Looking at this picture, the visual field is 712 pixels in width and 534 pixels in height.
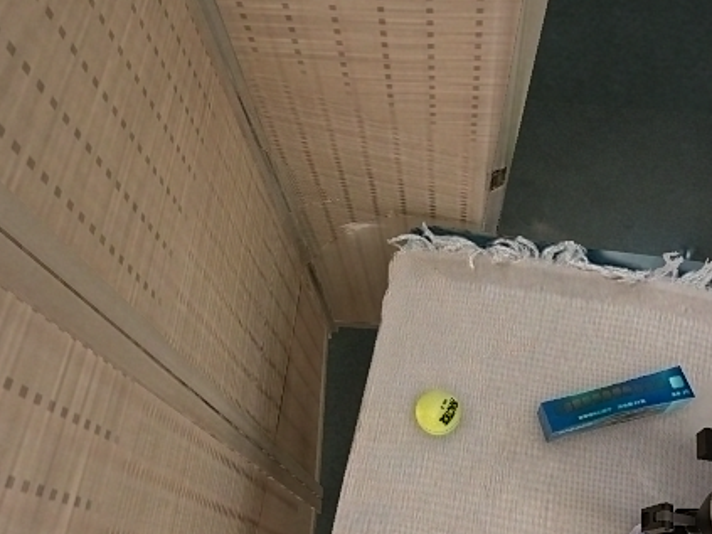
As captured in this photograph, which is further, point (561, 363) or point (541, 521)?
point (561, 363)

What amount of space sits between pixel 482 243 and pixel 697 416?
1.415ft

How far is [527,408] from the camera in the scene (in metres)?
0.88

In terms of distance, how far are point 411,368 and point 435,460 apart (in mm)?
148

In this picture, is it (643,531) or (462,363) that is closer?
(643,531)

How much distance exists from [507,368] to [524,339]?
56mm

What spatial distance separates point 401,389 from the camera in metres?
0.92

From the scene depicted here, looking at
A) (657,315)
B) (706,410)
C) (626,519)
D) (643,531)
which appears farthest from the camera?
(657,315)

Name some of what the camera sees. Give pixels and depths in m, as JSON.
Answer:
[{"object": "blue box", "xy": [670, 383], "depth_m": 0.809}, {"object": "yellow-green tennis ball", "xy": [438, 416], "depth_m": 0.829}]

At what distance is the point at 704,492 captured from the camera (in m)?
0.78

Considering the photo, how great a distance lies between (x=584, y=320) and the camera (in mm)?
935

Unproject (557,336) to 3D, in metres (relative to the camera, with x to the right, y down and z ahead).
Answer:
(0.322, 0.111, 0.929)

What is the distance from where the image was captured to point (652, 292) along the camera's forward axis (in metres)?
0.94

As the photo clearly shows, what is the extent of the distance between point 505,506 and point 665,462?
23.6cm

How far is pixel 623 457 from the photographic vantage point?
82.2 cm

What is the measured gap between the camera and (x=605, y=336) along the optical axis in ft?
3.01

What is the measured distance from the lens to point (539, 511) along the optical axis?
2.640 ft

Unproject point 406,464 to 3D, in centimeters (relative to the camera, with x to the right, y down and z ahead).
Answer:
(7.5, 29.0, 86.3)
